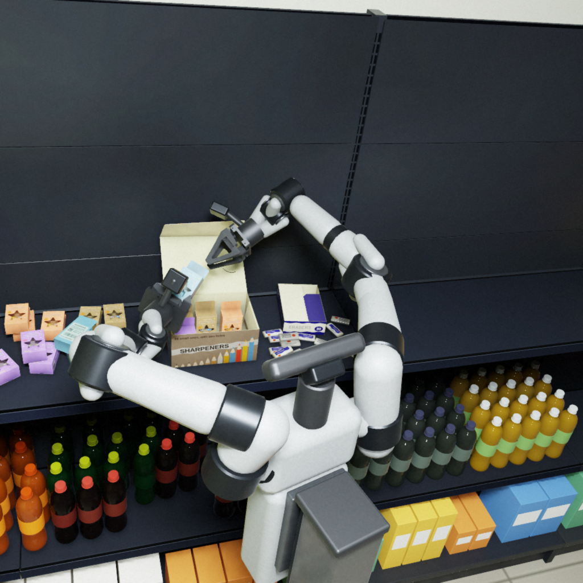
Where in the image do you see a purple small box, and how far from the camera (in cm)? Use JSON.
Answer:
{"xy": [28, 341], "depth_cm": 154.9}

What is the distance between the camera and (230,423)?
953 mm

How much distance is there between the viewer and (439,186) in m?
1.83

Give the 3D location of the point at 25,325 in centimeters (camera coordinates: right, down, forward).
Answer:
(-62.9, 8.1, 156.3)

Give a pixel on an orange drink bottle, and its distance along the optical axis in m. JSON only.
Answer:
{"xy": [33, 540], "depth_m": 1.761}

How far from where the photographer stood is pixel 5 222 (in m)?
1.53

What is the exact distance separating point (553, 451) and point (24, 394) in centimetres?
172.2

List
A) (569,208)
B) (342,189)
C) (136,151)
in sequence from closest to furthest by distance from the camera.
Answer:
1. (136,151)
2. (342,189)
3. (569,208)

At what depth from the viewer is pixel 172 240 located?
65.96 inches

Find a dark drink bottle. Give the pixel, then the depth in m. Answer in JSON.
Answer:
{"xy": [60, 502], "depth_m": 1.714}

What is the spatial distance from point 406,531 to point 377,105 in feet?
4.37

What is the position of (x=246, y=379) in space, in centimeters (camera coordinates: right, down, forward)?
(-10.8, 21.0, 158.0)

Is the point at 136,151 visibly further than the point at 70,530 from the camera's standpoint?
No

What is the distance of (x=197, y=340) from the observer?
155.1cm

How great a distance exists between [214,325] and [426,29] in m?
0.87

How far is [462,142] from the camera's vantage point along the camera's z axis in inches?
69.34

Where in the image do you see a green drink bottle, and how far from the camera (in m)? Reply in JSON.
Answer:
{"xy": [142, 497], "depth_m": 1.923}

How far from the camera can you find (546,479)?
7.675 ft

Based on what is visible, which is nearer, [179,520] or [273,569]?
[273,569]

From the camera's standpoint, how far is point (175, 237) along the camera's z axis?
168.0cm

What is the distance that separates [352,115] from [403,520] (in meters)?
1.26
